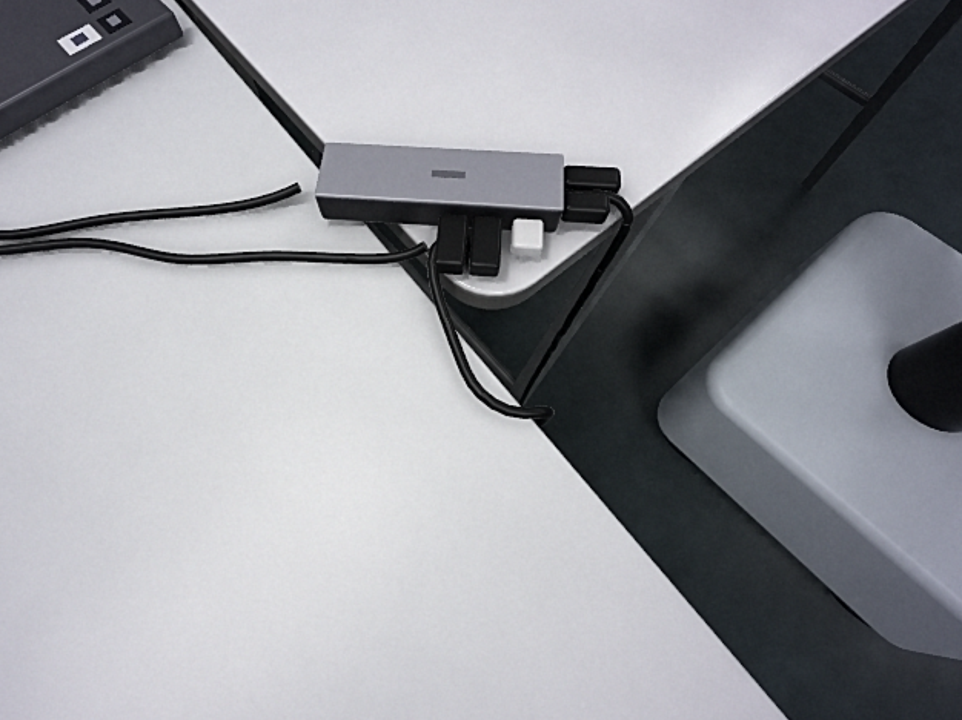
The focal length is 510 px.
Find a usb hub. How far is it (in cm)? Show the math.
Position in the image: (406, 195)
Edges: (318, 204), (605, 219)
Apparent size = √((605 − 318)² + (219 − 204)²) = 287 px
Physical size ≈ 13.6 cm
Distance from the camera = focal length × physical size / apparent size = 510 × 13.6 / 287 = 24.2 cm
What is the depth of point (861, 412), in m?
0.702
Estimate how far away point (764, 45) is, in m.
0.293
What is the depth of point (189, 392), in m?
0.230
